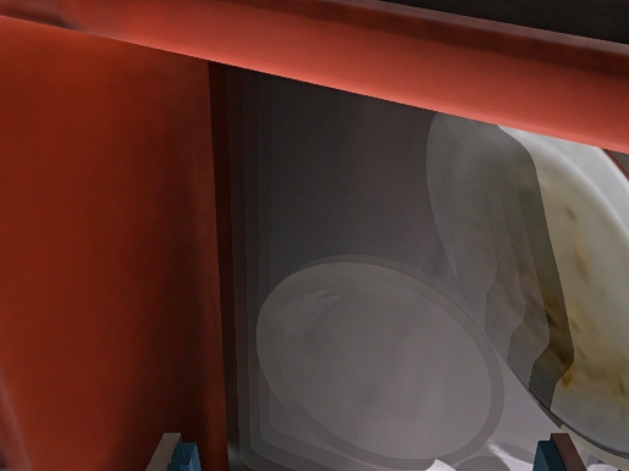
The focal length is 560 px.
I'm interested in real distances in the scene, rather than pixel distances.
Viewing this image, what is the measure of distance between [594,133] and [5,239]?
0.973 ft

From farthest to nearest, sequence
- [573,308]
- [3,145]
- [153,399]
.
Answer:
[153,399]
[573,308]
[3,145]

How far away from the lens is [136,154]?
37.4cm

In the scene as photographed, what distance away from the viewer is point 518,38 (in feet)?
0.463

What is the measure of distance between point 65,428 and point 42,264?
0.428ft

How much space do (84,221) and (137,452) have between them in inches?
8.77

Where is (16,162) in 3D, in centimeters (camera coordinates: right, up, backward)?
(-15.4, 3.7, -30.8)

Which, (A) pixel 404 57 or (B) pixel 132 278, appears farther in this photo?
(B) pixel 132 278

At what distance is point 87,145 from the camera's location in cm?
34.1

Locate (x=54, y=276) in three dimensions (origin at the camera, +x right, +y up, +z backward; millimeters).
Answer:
(-154, -25, -351)

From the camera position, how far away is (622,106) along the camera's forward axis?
0.133 m

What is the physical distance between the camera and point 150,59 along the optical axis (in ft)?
1.175

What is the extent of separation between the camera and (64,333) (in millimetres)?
371

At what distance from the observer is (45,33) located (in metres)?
0.287

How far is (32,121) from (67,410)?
7.85 inches

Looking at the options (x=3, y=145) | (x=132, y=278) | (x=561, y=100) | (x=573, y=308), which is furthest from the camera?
(x=132, y=278)

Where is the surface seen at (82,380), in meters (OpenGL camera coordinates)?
(-0.158, -0.100, -0.397)

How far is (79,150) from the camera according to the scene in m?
0.338

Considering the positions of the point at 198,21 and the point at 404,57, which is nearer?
the point at 404,57

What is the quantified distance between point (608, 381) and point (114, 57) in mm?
357

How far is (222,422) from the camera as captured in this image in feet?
1.901

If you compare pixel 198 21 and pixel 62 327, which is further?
pixel 62 327

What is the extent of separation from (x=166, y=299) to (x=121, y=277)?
5.5 cm
